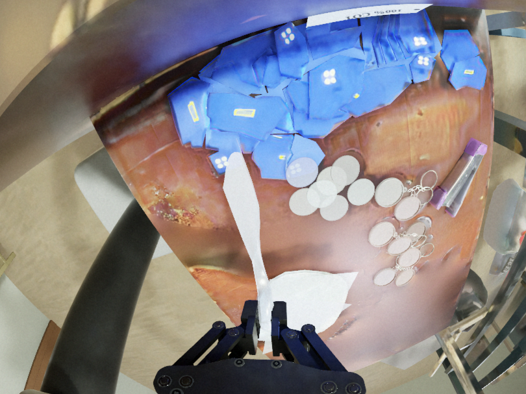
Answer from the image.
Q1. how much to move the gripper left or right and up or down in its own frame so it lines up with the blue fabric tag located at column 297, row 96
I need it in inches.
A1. 0.9 inches to the right, then 5.4 inches up.

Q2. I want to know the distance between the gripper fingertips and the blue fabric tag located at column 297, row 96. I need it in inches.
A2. 7.3 inches.

